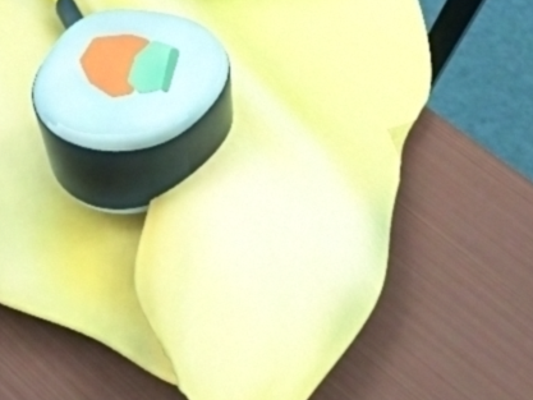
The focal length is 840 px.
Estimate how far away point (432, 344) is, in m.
0.180
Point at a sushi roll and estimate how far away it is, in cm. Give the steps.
Position in the image: (111, 155)
Opposite edges: (55, 177), (205, 26)
Size in pixels = sqrt((205 - 55)**2 + (177 - 26)**2) = 213 px
True size ~ 4.0 cm
Distance from the camera = focal length * true size / size in pixels = 840 * 4.0 / 213 = 15.8 cm
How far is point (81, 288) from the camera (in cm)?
16.0
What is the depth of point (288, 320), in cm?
15.1
